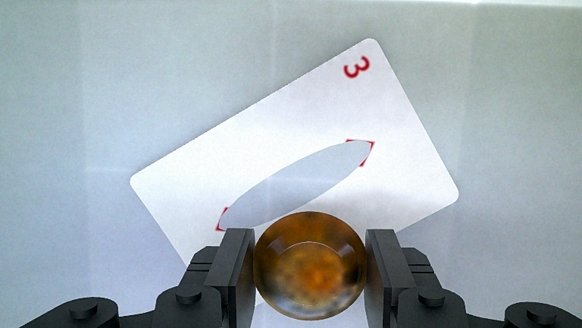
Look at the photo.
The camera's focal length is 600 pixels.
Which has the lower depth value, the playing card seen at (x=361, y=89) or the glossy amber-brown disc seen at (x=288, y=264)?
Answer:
the glossy amber-brown disc
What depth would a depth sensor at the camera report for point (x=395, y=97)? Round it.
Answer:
~18 centimetres
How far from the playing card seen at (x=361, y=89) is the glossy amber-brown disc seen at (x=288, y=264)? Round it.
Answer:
~6 centimetres
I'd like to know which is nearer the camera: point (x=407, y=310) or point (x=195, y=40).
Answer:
point (x=407, y=310)
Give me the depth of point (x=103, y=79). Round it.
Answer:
~18 centimetres
